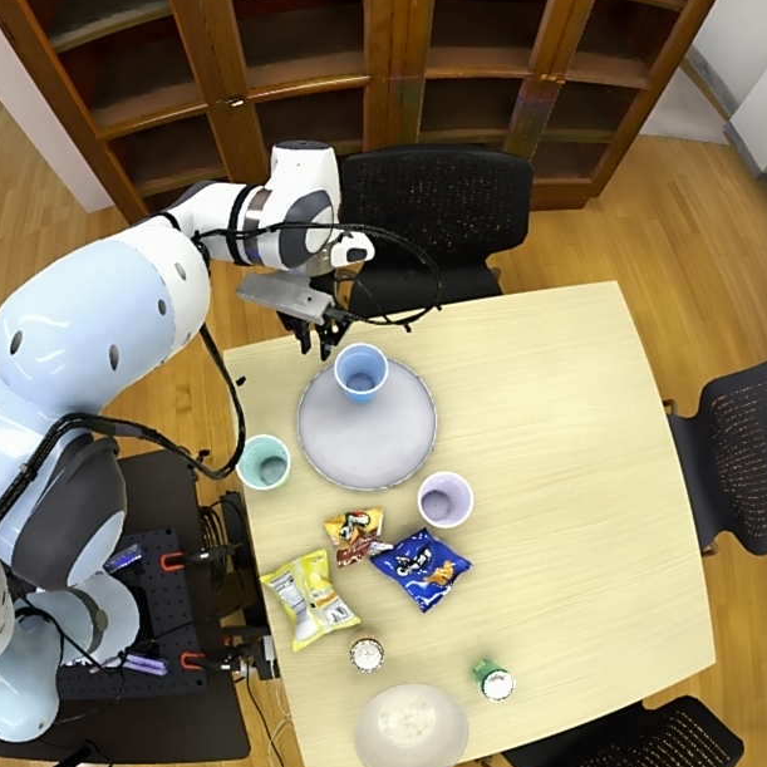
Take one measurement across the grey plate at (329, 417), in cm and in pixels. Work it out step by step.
Physical size ≈ 26.6 cm
Opposite edges: (297, 431), (436, 418)
Apparent size = sqrt((436 - 297)^2 + (431 - 418)^2) = 140 px
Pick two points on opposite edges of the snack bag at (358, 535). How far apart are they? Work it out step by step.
Physical size ≈ 9.0 cm
Opposite edges: (334, 543), (381, 528)
Apparent size = sqrt((381 - 334)^2 + (543 - 528)^2) = 49 px
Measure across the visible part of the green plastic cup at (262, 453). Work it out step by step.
Physical size ≈ 9.6 cm
Opposite edges: (262, 434), (262, 489)
Apparent size = 489 - 434 = 55 px
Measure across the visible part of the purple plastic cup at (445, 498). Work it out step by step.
Physical size ≈ 9.4 cm
Opposite edges: (445, 472), (445, 526)
Apparent size = 526 - 472 = 54 px
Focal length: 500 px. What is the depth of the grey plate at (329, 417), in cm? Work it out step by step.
Distance from the camera = focal length * physical size / apparent size = 500 * 26.6 / 140 = 95.0 cm
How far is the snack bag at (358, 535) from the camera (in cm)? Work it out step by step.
Distance from the camera = focal length * physical size / apparent size = 500 * 9.0 / 49 = 91.8 cm
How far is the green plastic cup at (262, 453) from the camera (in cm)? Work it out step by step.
Distance from the camera = focal length * physical size / apparent size = 500 * 9.6 / 55 = 87.3 cm
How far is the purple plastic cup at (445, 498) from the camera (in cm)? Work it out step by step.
Distance from the camera = focal length * physical size / apparent size = 500 * 9.4 / 54 = 87.0 cm
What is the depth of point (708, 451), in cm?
114.8
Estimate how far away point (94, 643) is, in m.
0.64
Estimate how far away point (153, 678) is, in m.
0.79
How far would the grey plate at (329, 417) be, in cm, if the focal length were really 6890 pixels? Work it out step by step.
Distance from the camera = focal length * physical size / apparent size = 6890 * 26.6 / 140 = 1309.1 cm
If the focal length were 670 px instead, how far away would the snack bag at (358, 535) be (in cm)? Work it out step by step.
Distance from the camera = focal length * physical size / apparent size = 670 * 9.0 / 49 = 123.1 cm
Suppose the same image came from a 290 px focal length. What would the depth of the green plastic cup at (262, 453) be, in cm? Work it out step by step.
Distance from the camera = focal length * physical size / apparent size = 290 * 9.6 / 55 = 50.6 cm
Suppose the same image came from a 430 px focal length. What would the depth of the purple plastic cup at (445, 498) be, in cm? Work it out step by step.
Distance from the camera = focal length * physical size / apparent size = 430 * 9.4 / 54 = 74.9 cm
